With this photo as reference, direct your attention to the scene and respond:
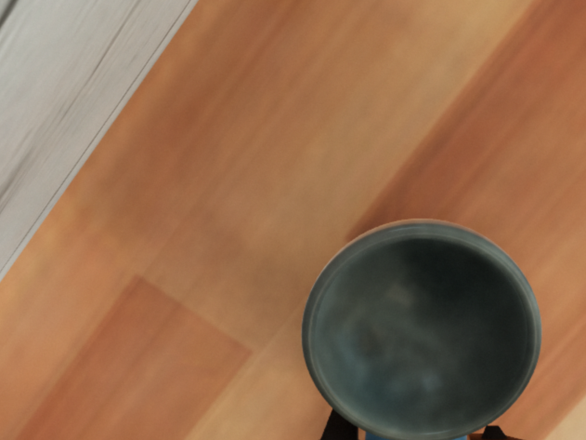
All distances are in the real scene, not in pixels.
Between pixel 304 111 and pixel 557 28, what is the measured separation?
49mm

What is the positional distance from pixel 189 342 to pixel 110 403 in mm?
22

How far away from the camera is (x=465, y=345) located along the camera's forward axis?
160 mm

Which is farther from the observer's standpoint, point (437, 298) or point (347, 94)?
point (347, 94)

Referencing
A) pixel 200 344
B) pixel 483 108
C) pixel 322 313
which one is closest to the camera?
pixel 322 313

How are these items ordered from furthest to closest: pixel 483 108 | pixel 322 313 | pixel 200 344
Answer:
pixel 200 344
pixel 483 108
pixel 322 313

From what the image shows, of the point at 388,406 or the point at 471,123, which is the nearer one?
the point at 388,406

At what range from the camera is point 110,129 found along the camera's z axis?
0.640 ft

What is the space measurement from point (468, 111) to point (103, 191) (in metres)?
0.071

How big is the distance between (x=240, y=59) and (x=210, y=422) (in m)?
0.076

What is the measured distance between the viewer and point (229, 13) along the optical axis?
7.33 inches

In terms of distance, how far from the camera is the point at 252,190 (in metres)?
0.196

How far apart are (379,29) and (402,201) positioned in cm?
3.3

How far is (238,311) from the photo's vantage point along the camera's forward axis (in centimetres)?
20.5

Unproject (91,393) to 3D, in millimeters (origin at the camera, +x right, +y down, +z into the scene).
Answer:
(-42, 36, 213)

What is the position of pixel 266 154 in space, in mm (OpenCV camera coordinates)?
(-5, -12, 194)

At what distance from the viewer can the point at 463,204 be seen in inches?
7.62

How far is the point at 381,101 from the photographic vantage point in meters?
0.189

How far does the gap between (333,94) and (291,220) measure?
0.026m

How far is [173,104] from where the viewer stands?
0.192m

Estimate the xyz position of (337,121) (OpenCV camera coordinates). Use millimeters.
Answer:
(8, -18, 191)

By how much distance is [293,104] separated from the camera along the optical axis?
0.190 m

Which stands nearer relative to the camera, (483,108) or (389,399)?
(389,399)
